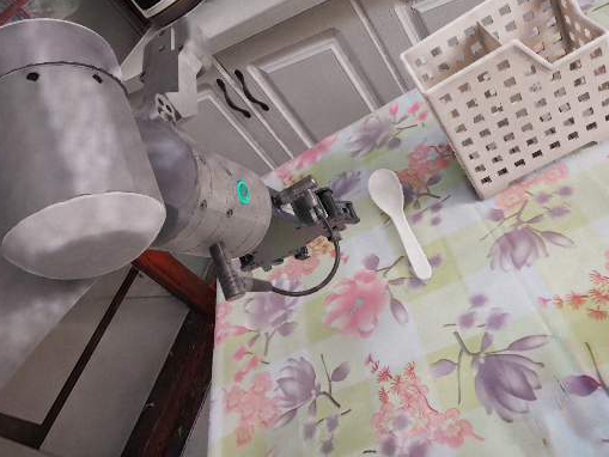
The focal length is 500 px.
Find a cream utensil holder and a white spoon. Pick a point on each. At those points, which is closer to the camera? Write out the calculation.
Cream utensil holder: pixel (504, 50), depth ≈ 40.6 cm
White spoon: pixel (389, 197), depth ≈ 59.3 cm
Depths: 40.6 < 59.3
Closer to the camera: cream utensil holder
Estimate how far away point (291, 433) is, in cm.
47.6
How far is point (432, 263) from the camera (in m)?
0.504
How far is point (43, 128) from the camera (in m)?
0.167
